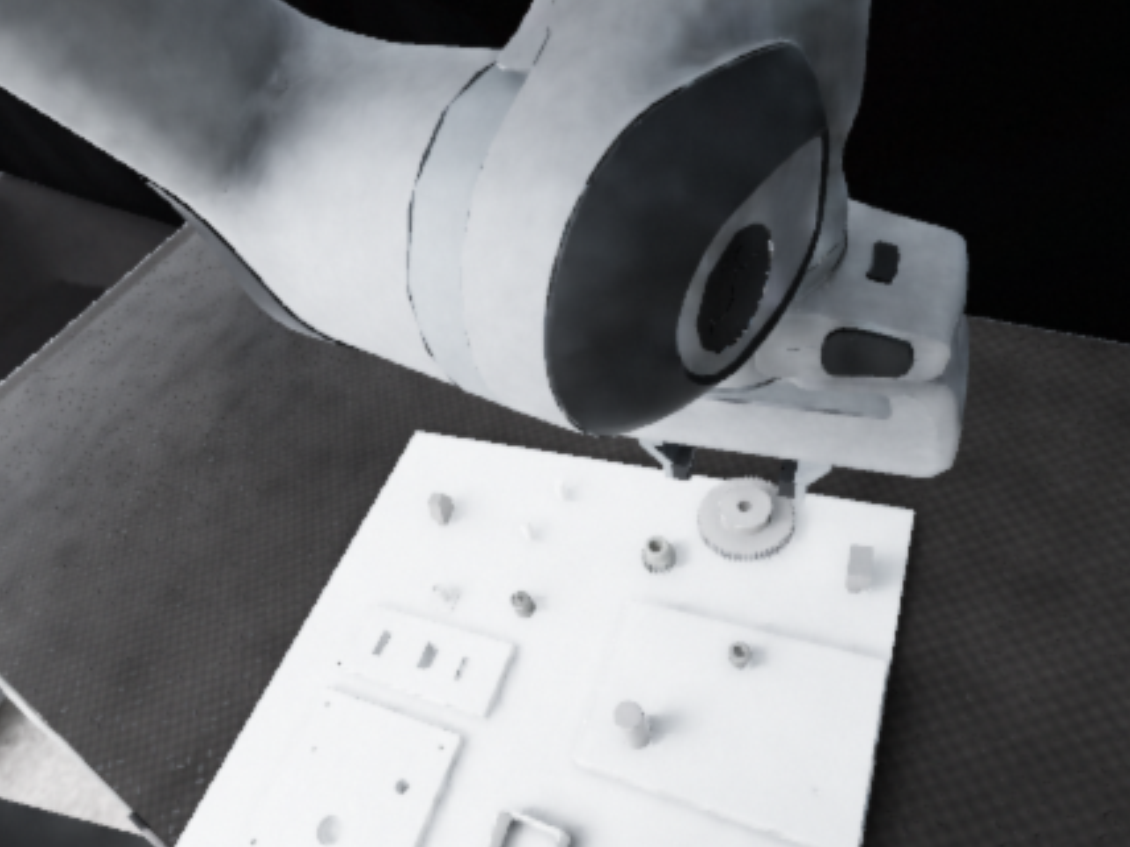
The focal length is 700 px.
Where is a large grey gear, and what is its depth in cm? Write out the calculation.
Position in the image: (743, 534)
Edges: (697, 519), (794, 519)
Apparent size = 794 − 697 = 97 px
True size ≈ 6.1 cm
Distance from the camera = focal length × true size ÷ apparent size = 700 × 6.1 ÷ 97 = 44.0 cm
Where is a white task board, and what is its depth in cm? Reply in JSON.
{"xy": [376, 761], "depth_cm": 43.8}
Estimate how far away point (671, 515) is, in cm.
49.0
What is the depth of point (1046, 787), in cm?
35.3
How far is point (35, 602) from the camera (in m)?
0.617
